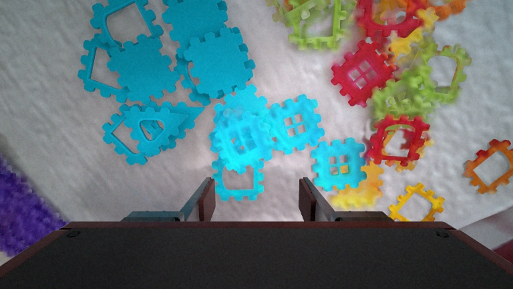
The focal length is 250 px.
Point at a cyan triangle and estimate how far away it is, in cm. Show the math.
Pixel: (174, 122)
Endpoints: (154, 155), (156, 111)
Span in pixels = √((156 − 154)² + (155 − 111)²) = 44 px
Physical span ≈ 4.4 cm
Distance = focal length × physical span ÷ span in pixels = 250 × 4.4 ÷ 44 = 25.0 cm
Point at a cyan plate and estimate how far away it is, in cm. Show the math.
Pixel: (147, 59)
Endpoints: (118, 83), (168, 55)
Span in pixels = √((168 − 118)² + (83 − 55)²) = 57 px
Physical span ≈ 5.5 cm
Distance = focal length × physical span ÷ span in pixels = 250 × 5.5 ÷ 57 = 24.1 cm
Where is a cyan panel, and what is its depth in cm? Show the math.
Pixel: (230, 115)
Endpoints: (215, 123), (244, 108)
Span in pixels = √((244 − 215)² + (123 − 108)²) = 33 px
Physical span ≈ 3.3 cm
Distance = focal length × physical span ÷ span in pixels = 250 × 3.3 ÷ 33 = 25.0 cm
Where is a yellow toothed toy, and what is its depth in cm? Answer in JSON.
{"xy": [402, 43], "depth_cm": 23.1}
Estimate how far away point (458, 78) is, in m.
0.244
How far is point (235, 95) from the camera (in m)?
0.245
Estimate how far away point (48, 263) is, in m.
0.077
